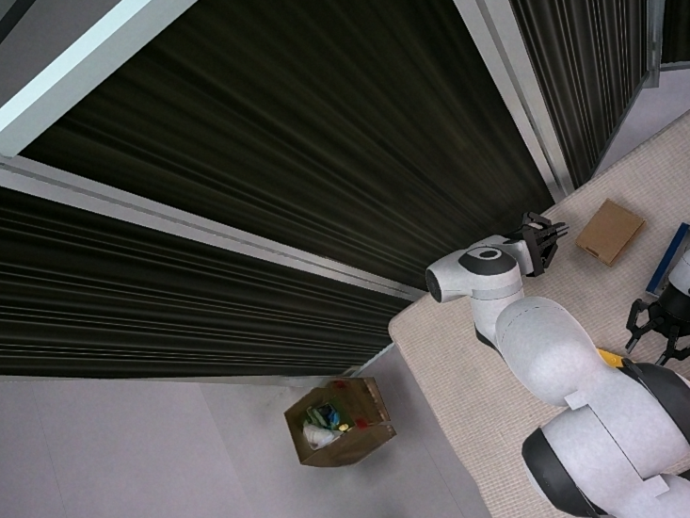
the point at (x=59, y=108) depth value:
0.526 meters.
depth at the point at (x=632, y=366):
0.664 meters.
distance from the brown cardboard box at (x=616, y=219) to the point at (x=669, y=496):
0.688 meters.
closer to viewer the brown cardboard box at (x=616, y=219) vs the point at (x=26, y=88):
The point at (x=26, y=88).
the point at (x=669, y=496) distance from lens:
0.624 meters.
